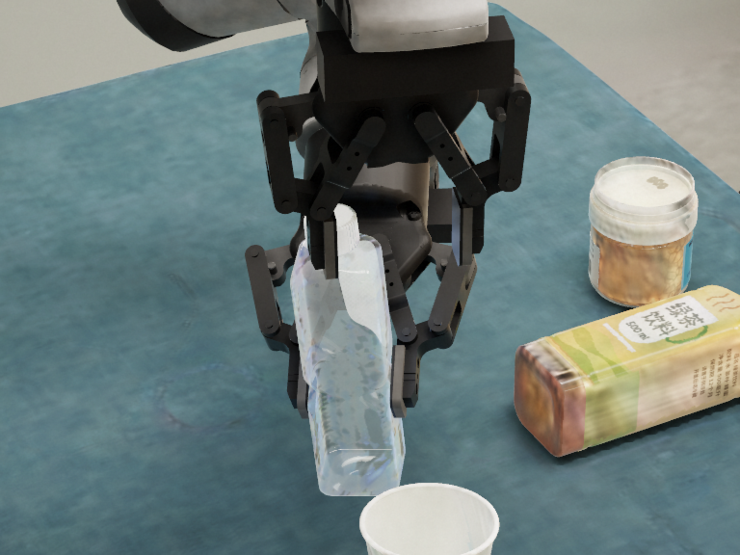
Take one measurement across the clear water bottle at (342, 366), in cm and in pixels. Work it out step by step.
True span ~ 5.1 cm
Opposite edges: (302, 372), (390, 361)
Span in pixels = sqrt((390 - 302)**2 + (372 - 361)**2) = 89 px
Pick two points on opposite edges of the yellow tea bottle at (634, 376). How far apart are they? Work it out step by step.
True span ~ 7.3 cm
Opposite edges: (615, 315), (650, 426)
Span in pixels = sqrt((650 - 615)**2 + (426 - 315)**2) = 116 px
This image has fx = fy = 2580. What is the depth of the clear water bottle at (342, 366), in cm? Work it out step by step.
Depth = focal length * true span / span in pixels = 2580 * 5.1 / 89 = 147.8 cm
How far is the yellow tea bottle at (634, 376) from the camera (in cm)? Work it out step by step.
Depth = focal length * true span / span in pixels = 2580 * 7.3 / 116 = 162.4 cm
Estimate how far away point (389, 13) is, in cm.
117.8
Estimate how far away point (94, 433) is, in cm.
161.2
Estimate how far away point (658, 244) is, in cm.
168.5
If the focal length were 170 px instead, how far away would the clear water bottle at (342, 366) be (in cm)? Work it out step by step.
Depth = focal length * true span / span in pixels = 170 * 5.1 / 89 = 9.7 cm
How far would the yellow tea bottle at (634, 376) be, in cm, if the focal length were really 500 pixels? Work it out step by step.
Depth = focal length * true span / span in pixels = 500 * 7.3 / 116 = 31.5 cm
